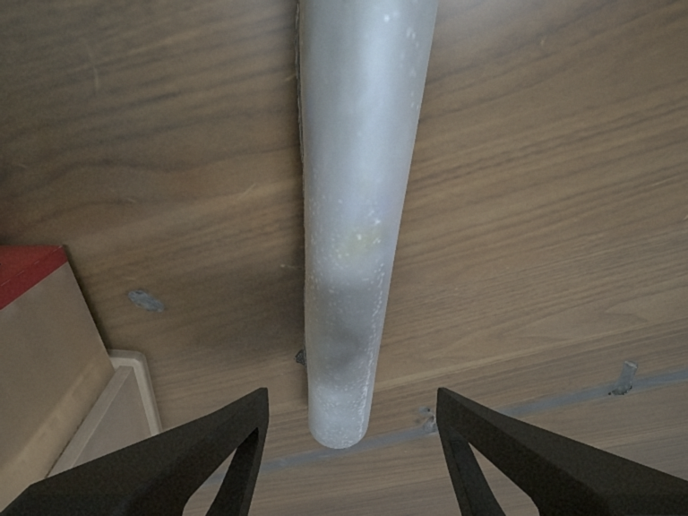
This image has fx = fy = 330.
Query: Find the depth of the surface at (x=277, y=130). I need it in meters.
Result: 0.15 meters
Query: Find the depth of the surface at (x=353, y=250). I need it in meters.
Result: 0.14 meters
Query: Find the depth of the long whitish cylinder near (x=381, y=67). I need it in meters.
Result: 0.10 meters
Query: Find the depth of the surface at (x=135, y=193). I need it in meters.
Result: 0.17 meters
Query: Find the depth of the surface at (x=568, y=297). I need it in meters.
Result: 0.22 meters
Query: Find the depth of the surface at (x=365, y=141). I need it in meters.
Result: 0.12 meters
